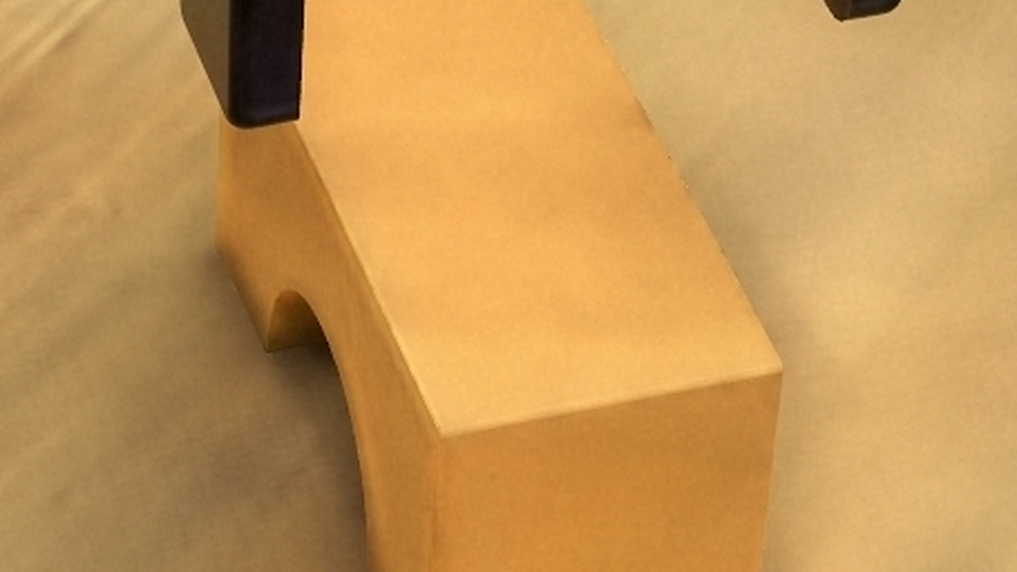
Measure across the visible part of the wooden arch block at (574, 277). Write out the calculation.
True span: about 4.2 cm
Edges: (342, 382), (703, 220)
Span in pixels = sqrt((703 - 342)^2 + (382 - 220)^2) = 396 px
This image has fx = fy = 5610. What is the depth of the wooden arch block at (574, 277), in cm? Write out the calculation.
Distance = focal length * true span / span in pixels = 5610 * 4.2 / 396 = 59.5 cm
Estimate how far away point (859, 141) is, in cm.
66.3
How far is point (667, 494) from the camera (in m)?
0.581
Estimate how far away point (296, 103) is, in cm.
56.6
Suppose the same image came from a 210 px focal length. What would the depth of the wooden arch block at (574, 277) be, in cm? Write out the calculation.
Distance = focal length * true span / span in pixels = 210 * 4.2 / 396 = 2.2 cm
